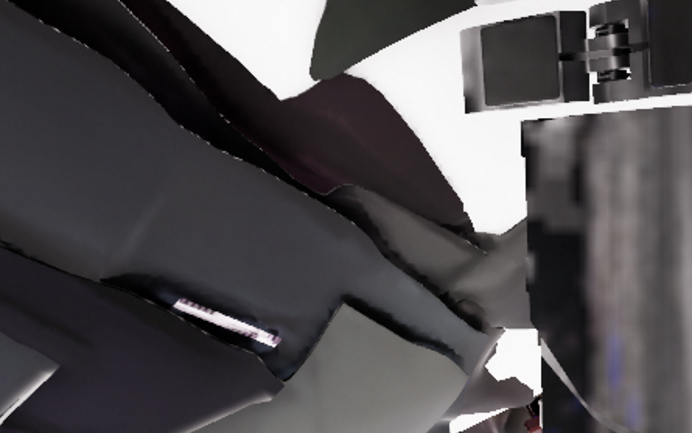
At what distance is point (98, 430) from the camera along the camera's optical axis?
18.5 cm

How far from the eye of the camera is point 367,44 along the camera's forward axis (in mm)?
196

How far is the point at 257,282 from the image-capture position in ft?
0.680

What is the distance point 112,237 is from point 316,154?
0.304 ft

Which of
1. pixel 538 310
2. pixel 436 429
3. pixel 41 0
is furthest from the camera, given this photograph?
pixel 436 429

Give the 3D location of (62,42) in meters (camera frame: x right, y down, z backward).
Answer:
(-0.076, -0.047, -0.134)

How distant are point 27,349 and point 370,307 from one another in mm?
142

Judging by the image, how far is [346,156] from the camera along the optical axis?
22.4cm

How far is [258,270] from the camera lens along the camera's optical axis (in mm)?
205

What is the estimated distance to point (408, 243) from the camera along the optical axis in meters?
0.251

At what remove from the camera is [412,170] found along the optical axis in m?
0.233

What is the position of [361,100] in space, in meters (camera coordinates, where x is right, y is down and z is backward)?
(0.006, -0.048, -0.211)

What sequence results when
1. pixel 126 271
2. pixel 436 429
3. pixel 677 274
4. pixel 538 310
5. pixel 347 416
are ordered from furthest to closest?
1. pixel 436 429
2. pixel 347 416
3. pixel 126 271
4. pixel 538 310
5. pixel 677 274

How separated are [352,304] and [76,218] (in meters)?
0.129

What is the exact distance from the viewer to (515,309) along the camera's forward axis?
29.6 centimetres

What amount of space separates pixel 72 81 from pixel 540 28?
124 mm

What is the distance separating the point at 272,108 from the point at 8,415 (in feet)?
0.451

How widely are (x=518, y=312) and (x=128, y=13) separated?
24.7cm

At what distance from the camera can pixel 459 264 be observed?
26.4cm

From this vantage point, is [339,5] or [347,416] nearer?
[339,5]

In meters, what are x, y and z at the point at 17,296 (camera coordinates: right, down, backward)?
(-0.096, 0.023, -0.151)

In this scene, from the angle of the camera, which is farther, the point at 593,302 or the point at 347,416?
the point at 347,416
